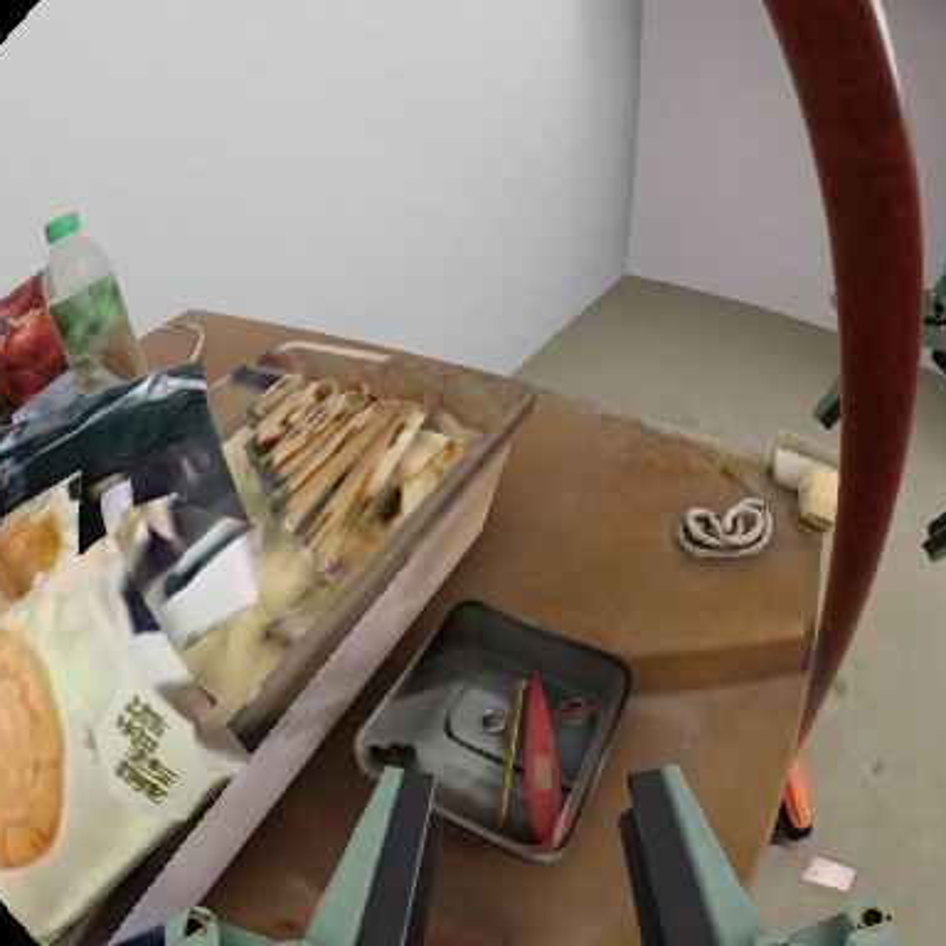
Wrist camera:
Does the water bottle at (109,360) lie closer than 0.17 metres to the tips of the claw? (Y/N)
N

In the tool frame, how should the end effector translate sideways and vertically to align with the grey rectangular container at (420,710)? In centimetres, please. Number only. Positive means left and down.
[4.5, 3.4]

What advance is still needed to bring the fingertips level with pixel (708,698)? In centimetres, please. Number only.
9.0

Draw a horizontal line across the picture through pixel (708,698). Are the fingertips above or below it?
below

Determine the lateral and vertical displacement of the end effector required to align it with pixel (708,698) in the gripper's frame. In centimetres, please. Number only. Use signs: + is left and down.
[-8.6, 4.4]

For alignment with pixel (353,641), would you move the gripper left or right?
left

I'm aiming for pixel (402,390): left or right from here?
left

